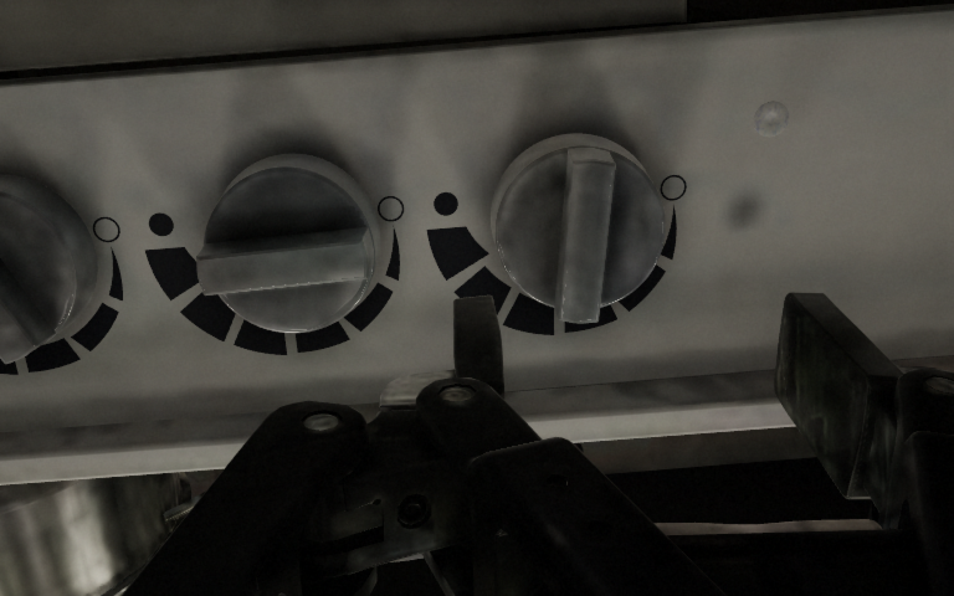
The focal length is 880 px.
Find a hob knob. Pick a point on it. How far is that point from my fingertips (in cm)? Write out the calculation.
Where the fingertips would meet: at (629, 331), depth ≈ 17.3 cm
Hob knob: at (314, 217), depth ≈ 20.8 cm
Ahead = object depth - fingertip depth = 20.8 - 17.3 = 3.5 cm
Right of the fingertips ≈ -6.8 cm
Down from the fingertips ≈ -2.5 cm
Distance = sqrt(ahead^2 + right^2 + down^2) = sqrt(3.5^2 + (-6.8)^2 + (-2.5)^2) = 8.0 cm
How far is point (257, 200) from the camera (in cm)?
20.6
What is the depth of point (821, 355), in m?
0.149
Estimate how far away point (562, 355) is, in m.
0.238
